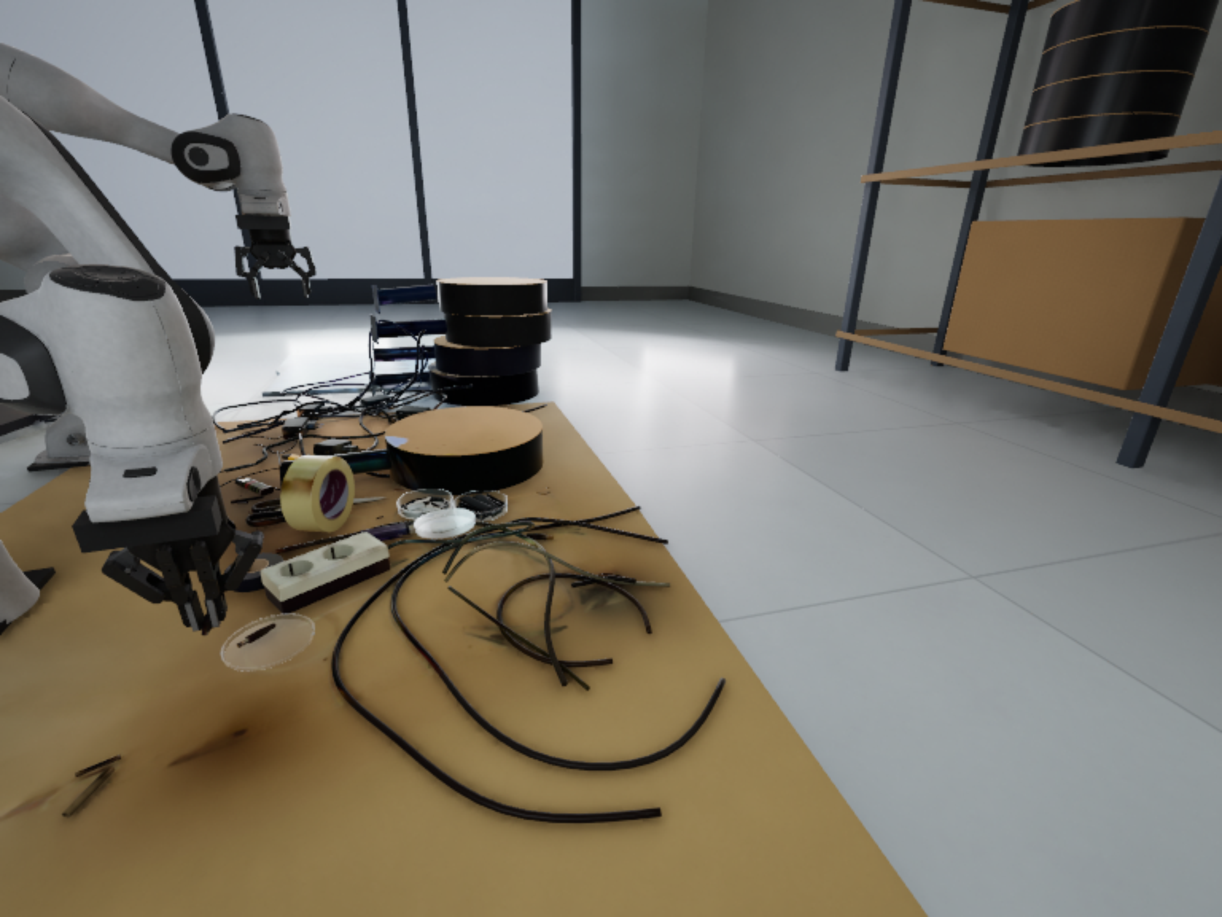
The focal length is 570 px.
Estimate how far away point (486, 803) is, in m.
0.47
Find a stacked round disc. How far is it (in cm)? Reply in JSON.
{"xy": [527, 327], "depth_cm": 153.3}
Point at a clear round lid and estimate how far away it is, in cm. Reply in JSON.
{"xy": [287, 640], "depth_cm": 65.6}
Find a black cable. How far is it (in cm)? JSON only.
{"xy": [471, 795], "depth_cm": 47.5}
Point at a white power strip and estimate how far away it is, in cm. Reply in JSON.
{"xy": [290, 591], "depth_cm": 69.7}
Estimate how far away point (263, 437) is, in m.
1.29
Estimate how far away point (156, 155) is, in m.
1.13
